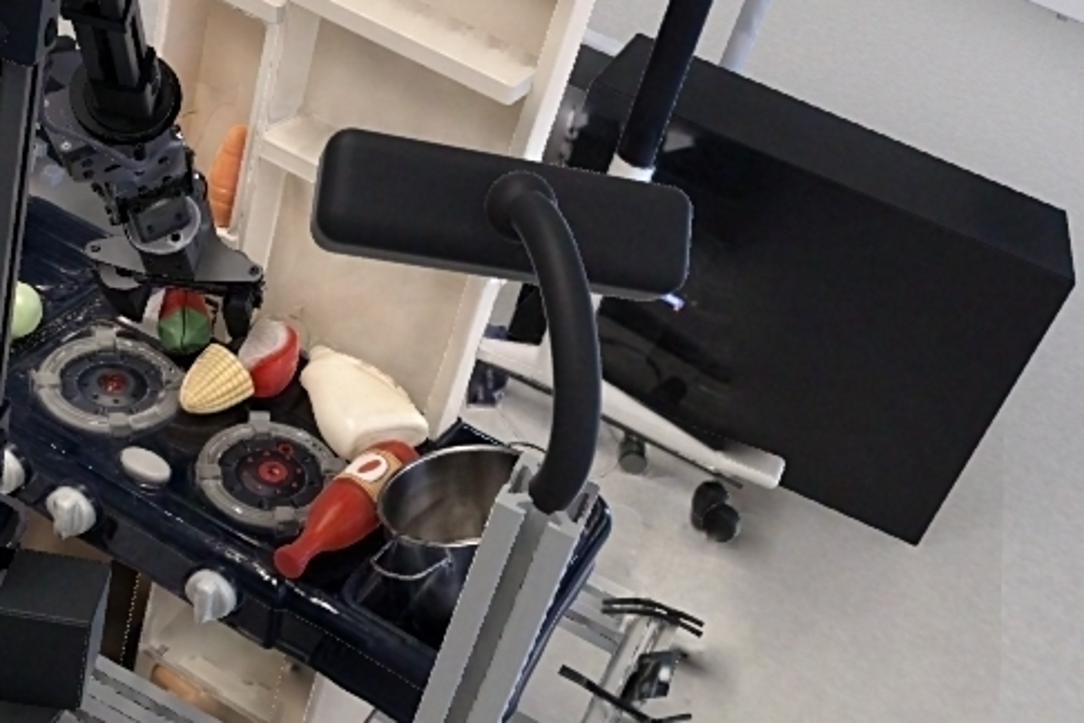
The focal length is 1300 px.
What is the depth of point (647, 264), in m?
0.319
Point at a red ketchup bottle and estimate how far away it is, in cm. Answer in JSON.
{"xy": [331, 527], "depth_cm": 67.8}
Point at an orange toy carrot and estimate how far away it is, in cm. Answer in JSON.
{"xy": [230, 152], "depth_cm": 74.7}
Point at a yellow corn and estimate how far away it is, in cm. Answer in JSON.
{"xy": [219, 367], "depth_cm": 73.8}
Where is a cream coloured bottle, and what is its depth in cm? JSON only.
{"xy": [355, 389], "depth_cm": 74.4}
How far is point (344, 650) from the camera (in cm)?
67.5
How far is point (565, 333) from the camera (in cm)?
27.9
